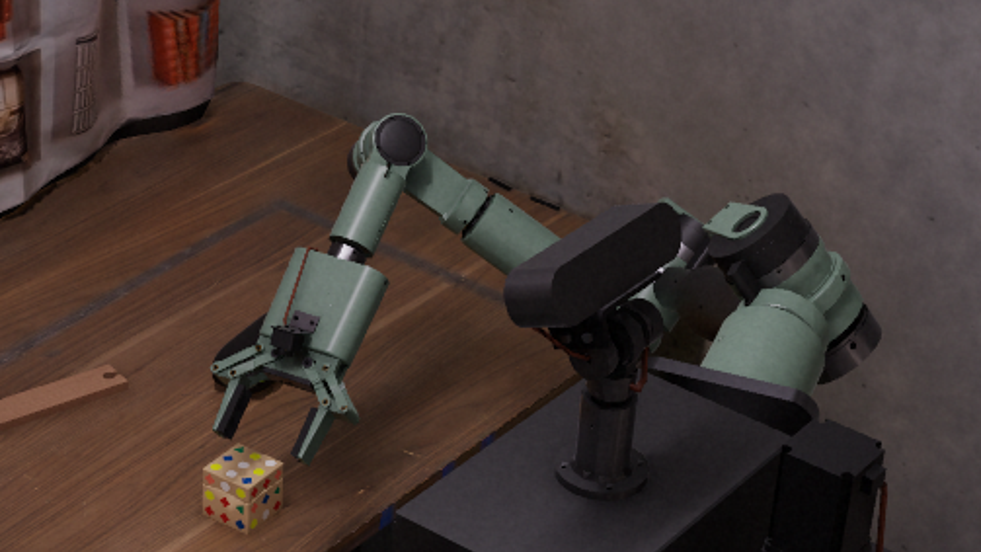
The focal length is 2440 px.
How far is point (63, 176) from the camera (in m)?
2.936
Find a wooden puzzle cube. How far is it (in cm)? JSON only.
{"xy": [235, 502], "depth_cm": 235.9}
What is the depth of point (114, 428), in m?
2.505
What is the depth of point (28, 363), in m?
2.591
